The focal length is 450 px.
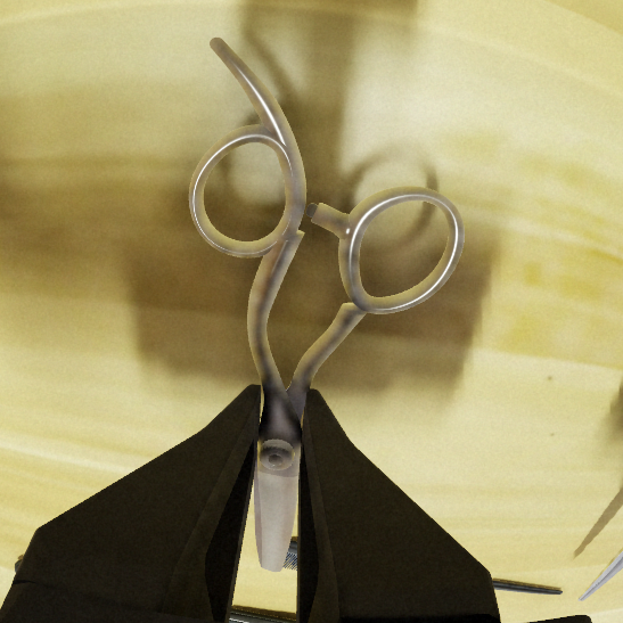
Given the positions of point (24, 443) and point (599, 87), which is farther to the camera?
point (24, 443)

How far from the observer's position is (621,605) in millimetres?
246

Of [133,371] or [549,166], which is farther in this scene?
[133,371]

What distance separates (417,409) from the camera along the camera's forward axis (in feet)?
0.49

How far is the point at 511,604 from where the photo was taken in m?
0.23

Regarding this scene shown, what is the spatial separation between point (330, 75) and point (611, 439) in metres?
0.17

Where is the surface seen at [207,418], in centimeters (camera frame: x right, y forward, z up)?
(-3.7, 15.3, -3.7)

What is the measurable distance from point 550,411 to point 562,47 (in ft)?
0.40

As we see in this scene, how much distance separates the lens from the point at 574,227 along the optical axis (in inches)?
4.63

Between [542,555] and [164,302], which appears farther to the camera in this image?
[542,555]

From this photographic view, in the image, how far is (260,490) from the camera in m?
0.13

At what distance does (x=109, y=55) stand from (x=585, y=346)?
0.17 metres

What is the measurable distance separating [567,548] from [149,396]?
226mm

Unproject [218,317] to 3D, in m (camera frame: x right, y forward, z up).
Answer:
(-0.028, 0.134, -0.002)

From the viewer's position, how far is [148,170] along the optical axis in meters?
0.11

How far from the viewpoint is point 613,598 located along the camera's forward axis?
0.777ft

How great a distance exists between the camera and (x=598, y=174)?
110 mm
